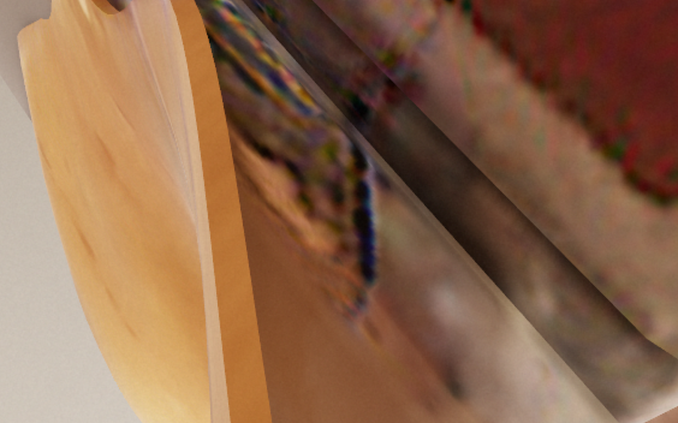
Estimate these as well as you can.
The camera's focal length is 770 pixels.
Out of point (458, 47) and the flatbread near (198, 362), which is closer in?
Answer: point (458, 47)
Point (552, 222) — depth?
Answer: approximately 11.2 centimetres
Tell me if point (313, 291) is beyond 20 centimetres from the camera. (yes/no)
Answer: no
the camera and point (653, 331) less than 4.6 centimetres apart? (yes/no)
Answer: no
